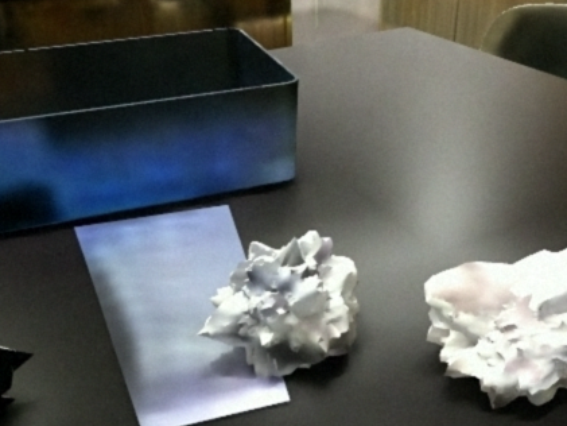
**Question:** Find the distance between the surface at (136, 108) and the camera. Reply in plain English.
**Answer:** The z-distance from the camera to the surface at (136, 108) is 63.6 cm.

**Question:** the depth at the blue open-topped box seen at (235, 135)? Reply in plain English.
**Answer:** The blue open-topped box seen at (235, 135) lies at roughly 68.9 cm from the camera.

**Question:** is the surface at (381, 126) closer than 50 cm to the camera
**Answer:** no

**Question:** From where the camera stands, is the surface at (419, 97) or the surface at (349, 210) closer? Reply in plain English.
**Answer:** Of the surface at (419, 97) and the surface at (349, 210), the one in front from the camera's view is the surface at (349, 210).

